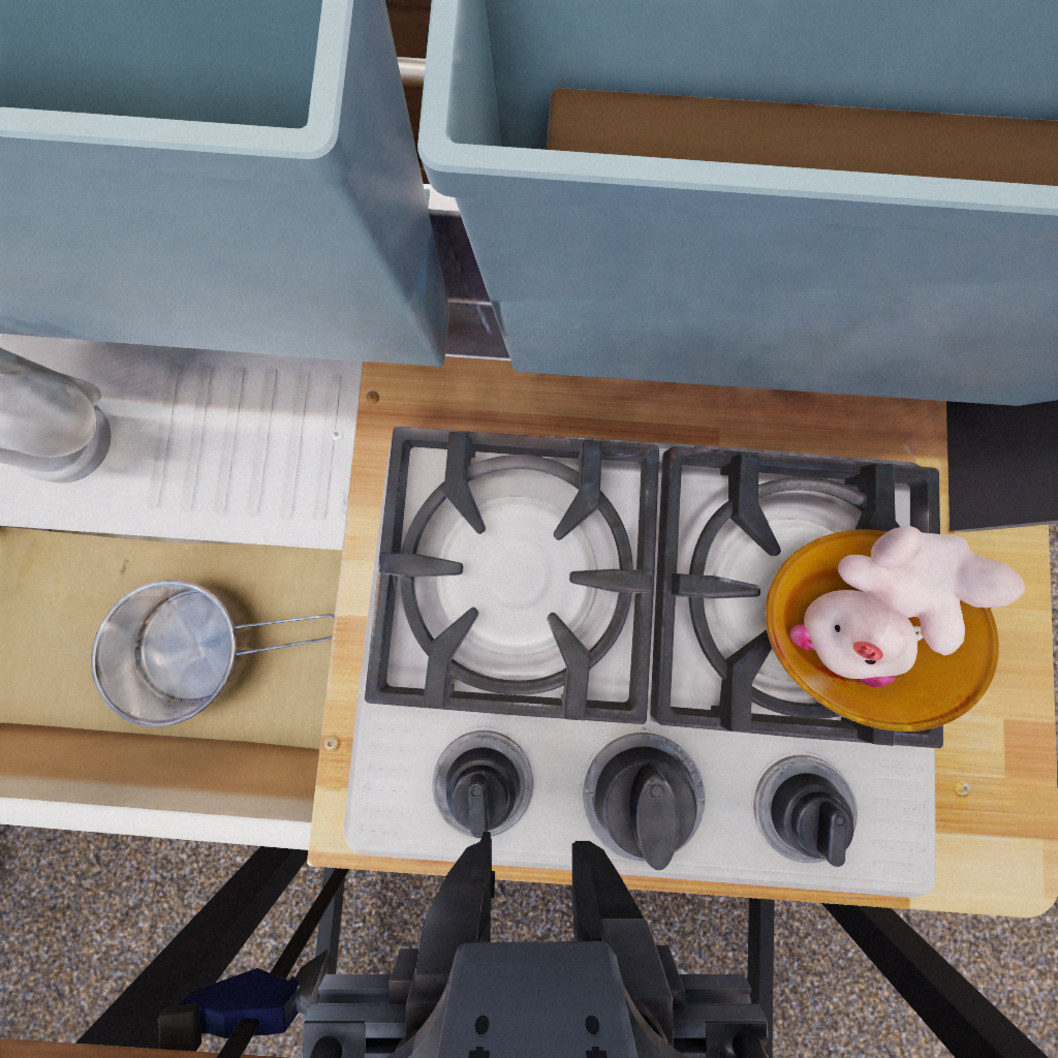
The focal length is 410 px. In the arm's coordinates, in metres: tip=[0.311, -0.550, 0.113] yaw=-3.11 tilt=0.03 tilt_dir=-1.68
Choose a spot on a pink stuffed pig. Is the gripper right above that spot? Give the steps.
Pink stuffed pig: at (896, 574)
Where the gripper would land: (530, 769)
Offset right in the image: about 0.137 m
Offset up in the image: about 0.096 m
Image right, in the arm's axes = (cos(yaw), sin(yaw)) = (cos(-3.11), sin(-3.11)) = (-1.000, -0.032)
Image up, in the arm's axes = (-sin(yaw), cos(yaw)) = (0.032, -1.000)
Move = offset right * image right + offset up * image up = 0.137 * (-1.000, -0.032) + 0.096 * (0.032, -1.000) = (-0.134, -0.100) m
New position = tip + move = (0.311, -0.550) + (-0.134, -0.100) = (0.177, -0.650) m
Distance to move = sqrt((-0.134)^2 + (-0.100)^2) = 0.167 m
Lined up (within 0.02 m)? 0.167 >= 0.02, so no
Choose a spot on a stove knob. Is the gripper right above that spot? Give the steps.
Stove knob: at (479, 804)
Where the gripper would land: (530, 769)
Offset right in the image: about -0.022 m
Offset up in the image: about -0.005 m
Image right, in the arm's axes = (cos(yaw), sin(yaw)) = (cos(-3.11), sin(-3.11)) = (-1.000, -0.032)
Image up, in the arm's axes = (-sin(yaw), cos(yaw)) = (0.032, -1.000)
Move = offset right * image right + offset up * image up = -0.022 * (-1.000, -0.032) + (-0.005) * (0.032, -1.000) = (0.022, 0.006) m
New position = tip + move = (0.311, -0.550) + (0.022, 0.006) = (0.333, -0.544) m
Distance to move = sqrt(0.022^2 + 0.006^2) = 0.023 m
Lined up (within 0.02 m)? 0.023 >= 0.02, so no
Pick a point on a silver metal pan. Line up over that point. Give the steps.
Silver metal pan: at (205, 634)
Where the gripper would land: (530, 769)
Offset right in the image: about -0.245 m
Offset up in the image: about 0.046 m
Image right, in the arm's axes = (cos(yaw), sin(yaw)) = (cos(-3.11), sin(-3.11)) = (-1.000, -0.032)
Image up, in the arm's axes = (-sin(yaw), cos(yaw)) = (0.032, -1.000)
Move = offset right * image right + offset up * image up = -0.245 * (-1.000, -0.032) + 0.046 * (0.032, -1.000) = (0.246, -0.038) m
New position = tip + move = (0.311, -0.550) + (0.246, -0.038) = (0.557, -0.588) m
Distance to move = sqrt(0.246^2 + (-0.038)^2) = 0.249 m
Lined up before moving (within 0.02 m)? 0.249 >= 0.02, so no
